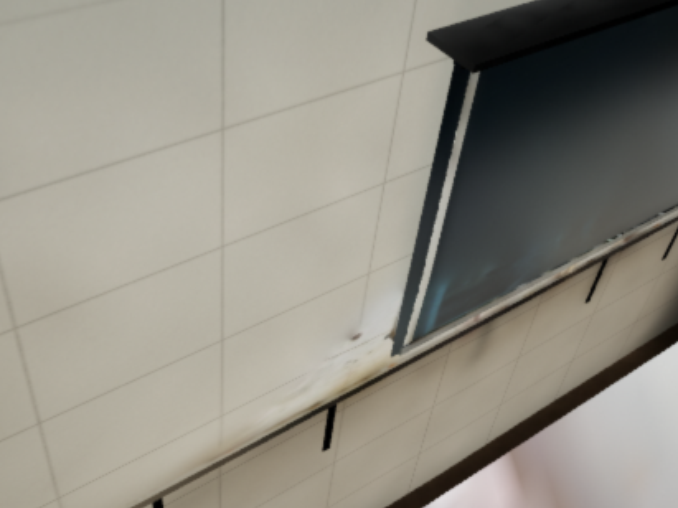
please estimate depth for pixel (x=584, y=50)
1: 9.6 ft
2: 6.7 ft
2: 6.7 ft
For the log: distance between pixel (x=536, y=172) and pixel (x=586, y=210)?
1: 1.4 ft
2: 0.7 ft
1: 1.4 ft
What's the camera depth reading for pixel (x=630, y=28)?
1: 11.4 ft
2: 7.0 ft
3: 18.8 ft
2: 7.0 ft
